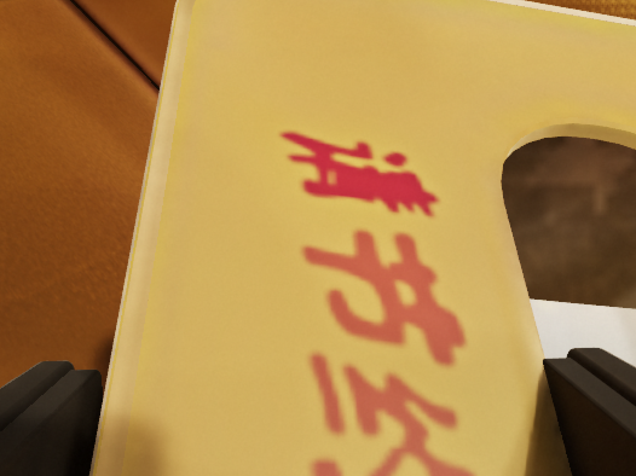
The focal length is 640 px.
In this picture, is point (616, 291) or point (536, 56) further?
point (616, 291)

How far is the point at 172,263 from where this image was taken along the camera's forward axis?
66 millimetres

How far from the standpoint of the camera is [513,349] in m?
0.068

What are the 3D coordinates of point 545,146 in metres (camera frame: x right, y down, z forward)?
(0.048, -0.019, 0.139)

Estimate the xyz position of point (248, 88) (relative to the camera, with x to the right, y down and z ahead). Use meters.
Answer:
(-0.009, -0.020, 0.086)

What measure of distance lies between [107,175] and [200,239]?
0.981 ft

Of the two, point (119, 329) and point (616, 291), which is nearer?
point (119, 329)

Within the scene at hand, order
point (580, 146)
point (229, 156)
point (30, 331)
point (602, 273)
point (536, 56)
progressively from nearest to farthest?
1. point (229, 156)
2. point (536, 56)
3. point (580, 146)
4. point (602, 273)
5. point (30, 331)

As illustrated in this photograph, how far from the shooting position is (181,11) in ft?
0.309

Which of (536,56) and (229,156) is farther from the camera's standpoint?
(536,56)

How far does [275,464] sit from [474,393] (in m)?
0.022

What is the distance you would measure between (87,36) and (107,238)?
16.6 centimetres

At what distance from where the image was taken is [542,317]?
0.102 m

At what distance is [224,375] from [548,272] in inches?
5.21

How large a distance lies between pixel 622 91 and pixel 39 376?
0.310ft

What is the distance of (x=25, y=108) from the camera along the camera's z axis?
36.8 cm

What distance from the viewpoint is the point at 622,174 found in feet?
0.480

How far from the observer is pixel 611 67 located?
0.357 ft

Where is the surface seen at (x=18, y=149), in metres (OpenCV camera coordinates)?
(-0.162, -0.048, 0.348)

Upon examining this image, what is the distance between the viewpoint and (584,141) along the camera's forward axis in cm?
13.9

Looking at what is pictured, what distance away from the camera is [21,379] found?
63mm

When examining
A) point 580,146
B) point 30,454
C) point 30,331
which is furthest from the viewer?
point 30,331
